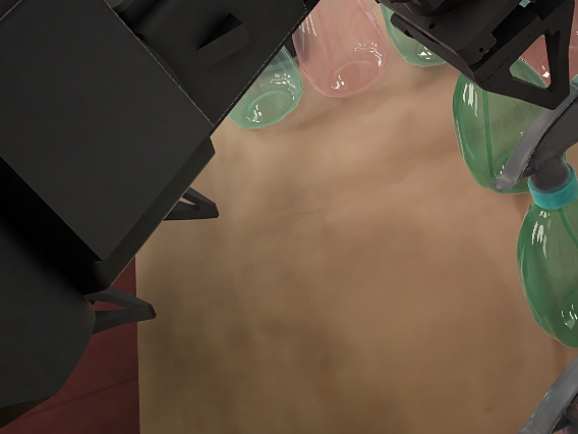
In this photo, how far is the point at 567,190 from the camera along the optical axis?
0.69 metres

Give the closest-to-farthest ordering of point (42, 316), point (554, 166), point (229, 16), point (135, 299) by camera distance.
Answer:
1. point (42, 316)
2. point (229, 16)
3. point (554, 166)
4. point (135, 299)

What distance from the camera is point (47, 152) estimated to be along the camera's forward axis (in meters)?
0.38

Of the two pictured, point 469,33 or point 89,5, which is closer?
point 89,5

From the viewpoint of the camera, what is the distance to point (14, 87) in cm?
37.7

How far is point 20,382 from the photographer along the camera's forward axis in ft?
1.16

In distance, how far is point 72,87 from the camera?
1.284ft

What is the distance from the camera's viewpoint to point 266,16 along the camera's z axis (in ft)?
1.59

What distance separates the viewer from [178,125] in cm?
41.7

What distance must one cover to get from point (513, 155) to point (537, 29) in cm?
13.1

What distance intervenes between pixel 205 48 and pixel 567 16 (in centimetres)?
22.3

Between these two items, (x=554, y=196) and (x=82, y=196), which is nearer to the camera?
(x=82, y=196)

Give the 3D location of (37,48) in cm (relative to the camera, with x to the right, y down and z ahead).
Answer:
(-8.9, -5.9, 38.5)

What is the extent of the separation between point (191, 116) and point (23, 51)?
0.07m

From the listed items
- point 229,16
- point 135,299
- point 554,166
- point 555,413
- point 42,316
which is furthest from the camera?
point 135,299

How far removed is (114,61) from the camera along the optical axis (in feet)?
1.32

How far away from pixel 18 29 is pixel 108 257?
0.09 m

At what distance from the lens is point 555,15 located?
56.4 cm

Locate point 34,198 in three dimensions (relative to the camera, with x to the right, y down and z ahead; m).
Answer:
(-0.088, -0.007, 0.379)

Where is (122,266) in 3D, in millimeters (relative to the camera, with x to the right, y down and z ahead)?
(-62, 18, 407)

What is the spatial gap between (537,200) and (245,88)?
280mm
